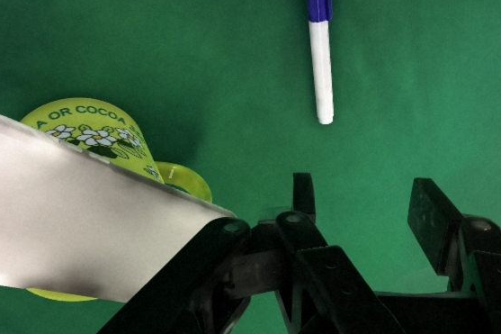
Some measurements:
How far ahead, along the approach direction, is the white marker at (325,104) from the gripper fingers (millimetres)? 187 mm.
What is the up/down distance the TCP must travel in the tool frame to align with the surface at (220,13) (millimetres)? 70 mm up.
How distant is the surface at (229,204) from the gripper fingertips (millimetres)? 214 mm.
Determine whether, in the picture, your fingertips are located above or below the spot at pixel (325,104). Below.
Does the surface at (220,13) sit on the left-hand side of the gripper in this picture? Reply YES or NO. YES.
